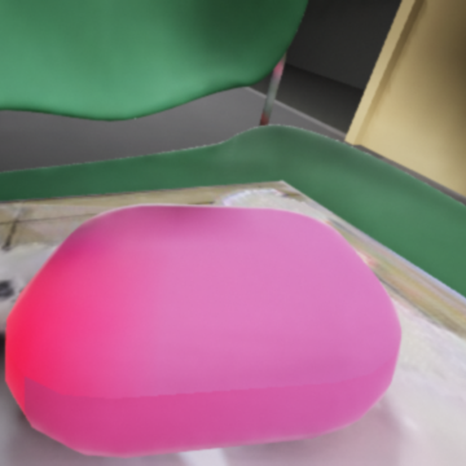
Tell me how far into the scene the pink rounded block sits, measured from the camera. Measure in mm.
Answer: 51 millimetres
With the gripper opened to 60 millimetres, will the pink rounded block fit between the fingers?
Answer: No
